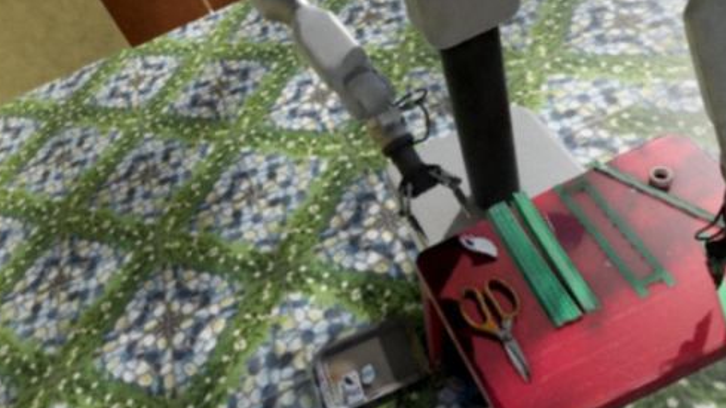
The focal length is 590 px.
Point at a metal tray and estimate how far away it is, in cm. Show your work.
Pixel: (392, 337)
Edges: (320, 384), (420, 342)
Apparent size = sqrt((420 - 320)^2 + (384 - 342)^2) = 108 px
True size: about 29.6 cm
Depth = focal length * true size / apparent size = 590 * 29.6 / 108 = 161.7 cm
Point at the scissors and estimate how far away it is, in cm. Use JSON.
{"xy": [511, 349], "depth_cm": 102.2}
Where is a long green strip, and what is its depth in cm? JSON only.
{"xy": [570, 276], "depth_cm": 108.6}
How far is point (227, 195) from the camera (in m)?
2.264
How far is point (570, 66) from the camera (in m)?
2.219
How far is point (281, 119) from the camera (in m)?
2.491
